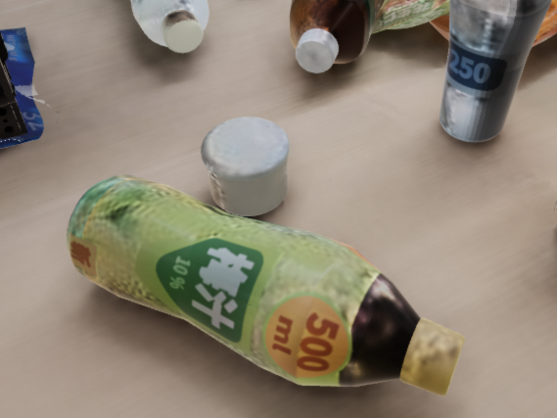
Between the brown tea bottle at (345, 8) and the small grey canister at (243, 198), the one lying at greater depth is the brown tea bottle.
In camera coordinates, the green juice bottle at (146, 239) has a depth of 291 mm.
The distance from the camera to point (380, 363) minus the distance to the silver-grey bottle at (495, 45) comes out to -91 mm.
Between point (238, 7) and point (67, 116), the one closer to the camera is point (67, 116).
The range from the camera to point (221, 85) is 474 mm.
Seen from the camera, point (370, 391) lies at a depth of 298 mm.
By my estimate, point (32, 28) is 546 mm from the camera.
